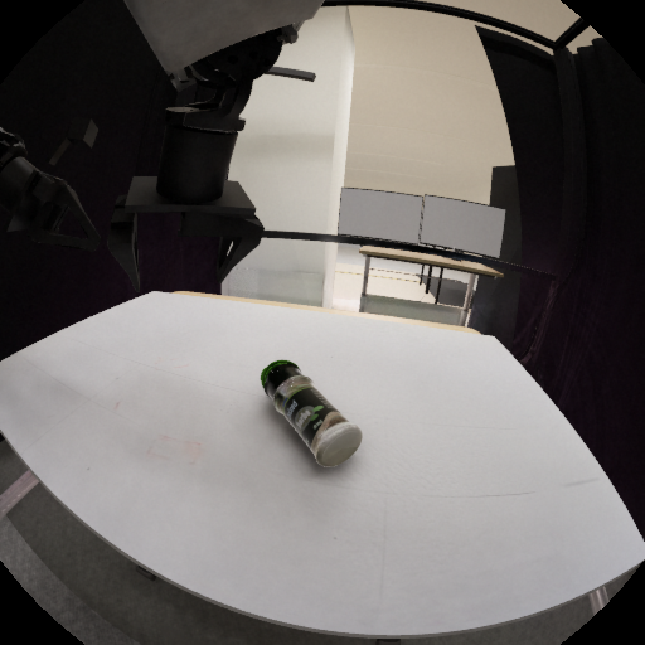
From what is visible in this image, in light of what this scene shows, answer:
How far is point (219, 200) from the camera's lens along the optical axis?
0.627 feet

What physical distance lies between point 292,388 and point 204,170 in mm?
183

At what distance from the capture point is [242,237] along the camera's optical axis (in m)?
0.216

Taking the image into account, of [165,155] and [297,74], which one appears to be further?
[297,74]

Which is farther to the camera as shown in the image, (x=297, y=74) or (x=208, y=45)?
(x=297, y=74)

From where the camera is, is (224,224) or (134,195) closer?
(134,195)

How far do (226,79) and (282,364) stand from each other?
0.236 metres

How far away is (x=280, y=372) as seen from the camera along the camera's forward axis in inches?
9.70

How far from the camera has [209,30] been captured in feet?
0.209

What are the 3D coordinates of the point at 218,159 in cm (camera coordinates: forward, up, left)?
(16.2, 11.6, 7.4)

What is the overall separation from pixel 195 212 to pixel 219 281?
100 mm

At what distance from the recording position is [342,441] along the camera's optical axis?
0.183m

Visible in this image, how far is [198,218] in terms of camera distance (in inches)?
7.23

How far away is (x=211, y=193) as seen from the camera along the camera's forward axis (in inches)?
7.08

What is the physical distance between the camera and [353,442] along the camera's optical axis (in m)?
0.191

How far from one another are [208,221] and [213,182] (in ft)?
0.102

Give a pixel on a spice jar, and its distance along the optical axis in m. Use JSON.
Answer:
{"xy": [329, 423], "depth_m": 0.186}

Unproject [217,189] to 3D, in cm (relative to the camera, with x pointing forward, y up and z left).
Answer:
(18.3, 10.1, 8.0)
